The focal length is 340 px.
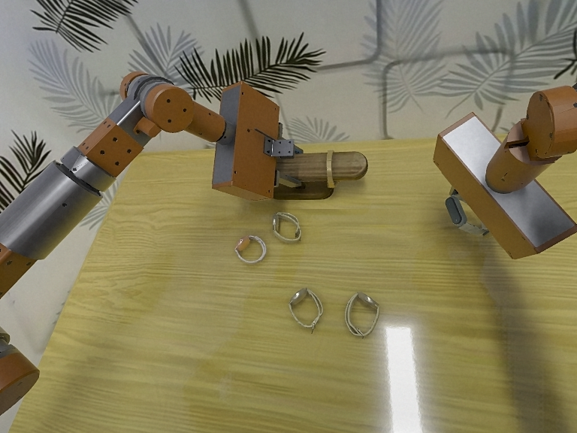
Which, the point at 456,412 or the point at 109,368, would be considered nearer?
the point at 456,412

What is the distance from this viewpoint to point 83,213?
35.5 cm

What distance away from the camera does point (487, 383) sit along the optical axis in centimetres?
44.0

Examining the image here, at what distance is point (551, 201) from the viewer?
337mm

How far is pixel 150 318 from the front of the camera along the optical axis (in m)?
0.602

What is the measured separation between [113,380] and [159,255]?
0.221 m

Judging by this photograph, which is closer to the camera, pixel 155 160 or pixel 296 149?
pixel 296 149

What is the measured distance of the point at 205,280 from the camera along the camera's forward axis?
0.616 meters

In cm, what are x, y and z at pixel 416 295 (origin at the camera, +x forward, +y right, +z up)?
(51.8, 19.3, -12.0)

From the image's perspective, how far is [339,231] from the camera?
60.6 centimetres

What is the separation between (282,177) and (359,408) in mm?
358

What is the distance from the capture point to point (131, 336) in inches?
23.31

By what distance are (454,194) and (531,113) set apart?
271mm

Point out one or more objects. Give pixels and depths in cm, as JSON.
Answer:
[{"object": "white band watch", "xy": [242, 243], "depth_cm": 60.8}, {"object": "light grey band watch", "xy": [457, 212], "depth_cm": 49.1}, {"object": "beige band watch", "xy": [366, 297], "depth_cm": 49.8}]

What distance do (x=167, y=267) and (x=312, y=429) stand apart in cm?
37.3

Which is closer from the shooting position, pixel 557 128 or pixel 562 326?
pixel 557 128

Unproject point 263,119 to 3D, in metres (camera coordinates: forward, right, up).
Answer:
(0.530, -0.039, 0.150)

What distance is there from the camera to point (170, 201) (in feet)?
2.423
